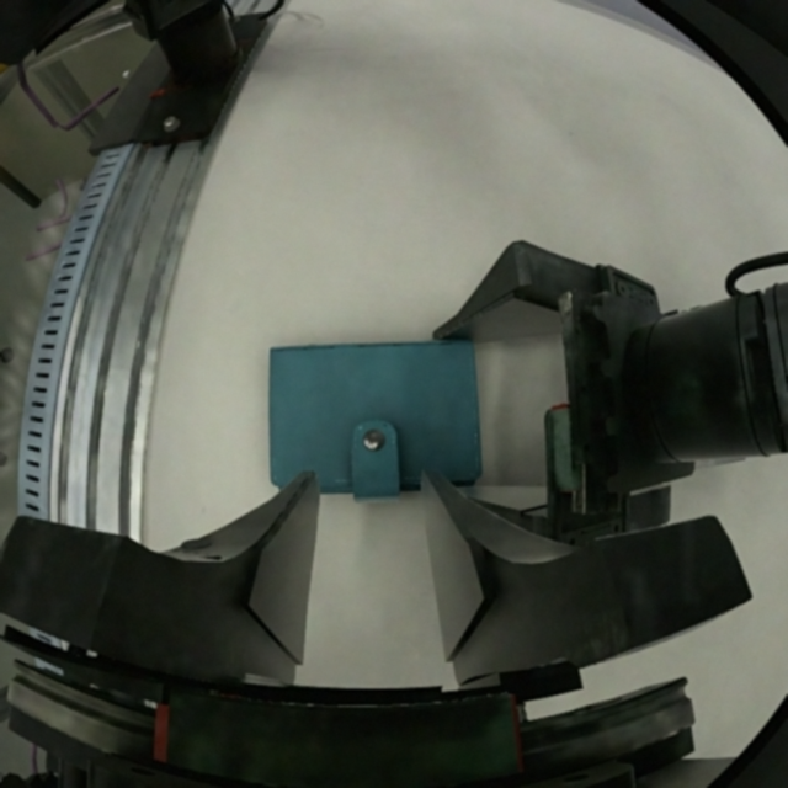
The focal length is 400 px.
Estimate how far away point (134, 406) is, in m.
0.222
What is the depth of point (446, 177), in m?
0.239
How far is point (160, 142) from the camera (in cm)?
23.9
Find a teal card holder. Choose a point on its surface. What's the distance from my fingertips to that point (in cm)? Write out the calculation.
Where the fingertips would meet: at (366, 467), depth: about 14.3 cm
Teal card holder: at (377, 392), depth: about 19.7 cm
Ahead = object depth - fingertip depth = 19.7 - 14.3 = 5.4 cm
Right of the fingertips: about 0.2 cm
Down from the fingertips: about -2.8 cm
Straight-line distance = sqrt(ahead^2 + right^2 + down^2) = sqrt(5.4^2 + 0.2^2 + (-2.8)^2) = 6.1 cm
